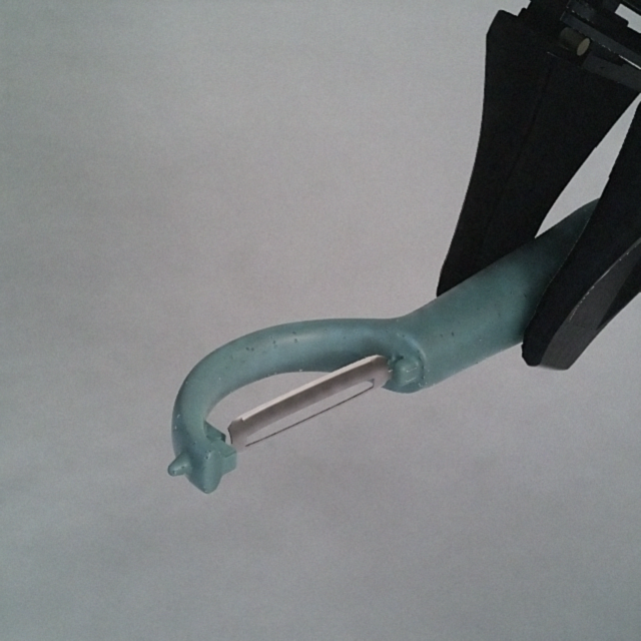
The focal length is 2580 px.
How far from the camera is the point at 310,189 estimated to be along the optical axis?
0.853 m

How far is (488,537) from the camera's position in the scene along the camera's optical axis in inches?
27.34

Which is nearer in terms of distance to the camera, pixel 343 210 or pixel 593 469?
pixel 593 469

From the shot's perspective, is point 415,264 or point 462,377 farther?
point 415,264

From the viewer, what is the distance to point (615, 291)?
62.8 cm

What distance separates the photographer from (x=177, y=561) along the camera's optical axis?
688 mm

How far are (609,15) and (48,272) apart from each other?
0.829 feet

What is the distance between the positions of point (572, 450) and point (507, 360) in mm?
49

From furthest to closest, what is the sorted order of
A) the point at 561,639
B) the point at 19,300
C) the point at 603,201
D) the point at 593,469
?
the point at 19,300
the point at 593,469
the point at 561,639
the point at 603,201

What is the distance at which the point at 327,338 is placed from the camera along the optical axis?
603mm

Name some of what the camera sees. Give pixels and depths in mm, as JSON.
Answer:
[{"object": "green peeler", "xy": [511, 292], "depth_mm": 618}]

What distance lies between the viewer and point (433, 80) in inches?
36.07

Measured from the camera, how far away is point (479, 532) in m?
0.696

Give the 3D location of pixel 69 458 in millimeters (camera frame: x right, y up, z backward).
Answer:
(-71, -39, -728)

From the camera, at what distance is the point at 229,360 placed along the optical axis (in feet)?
1.942

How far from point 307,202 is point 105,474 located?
6.25 inches

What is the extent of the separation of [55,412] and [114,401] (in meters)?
0.018

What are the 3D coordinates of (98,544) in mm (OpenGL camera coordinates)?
(-60, -60, -695)
